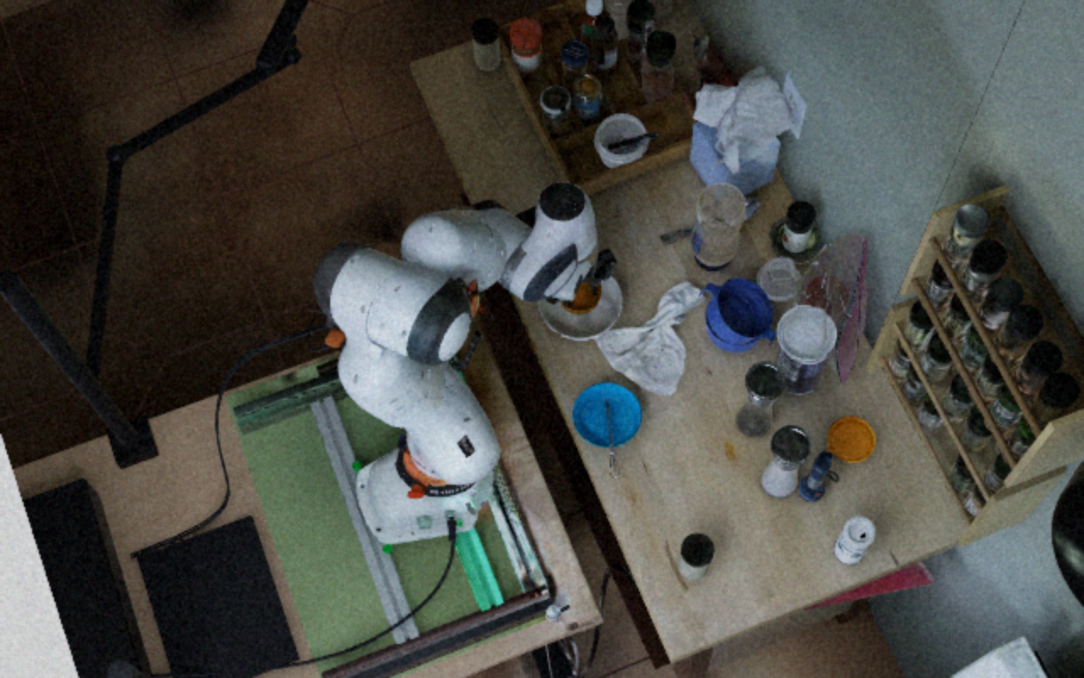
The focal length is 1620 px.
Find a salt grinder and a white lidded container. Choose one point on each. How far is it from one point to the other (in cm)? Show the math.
Salt grinder: pixel (791, 441), depth ≈ 250.1 cm
White lidded container: pixel (815, 331), depth ≈ 255.0 cm
Gap in the image plane ≈ 17.6 cm
Depth gap = 255.0 - 250.1 = 4.9 cm
Straight-line distance = sqrt(gap in the image plane^2 + depth gap^2) = sqrt(17.6^2 + 4.9^2) = 18.3 cm
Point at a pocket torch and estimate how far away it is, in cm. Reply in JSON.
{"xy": [817, 490], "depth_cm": 261.7}
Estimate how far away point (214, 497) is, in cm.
273.7
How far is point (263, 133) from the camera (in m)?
3.987
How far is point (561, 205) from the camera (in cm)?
238.3
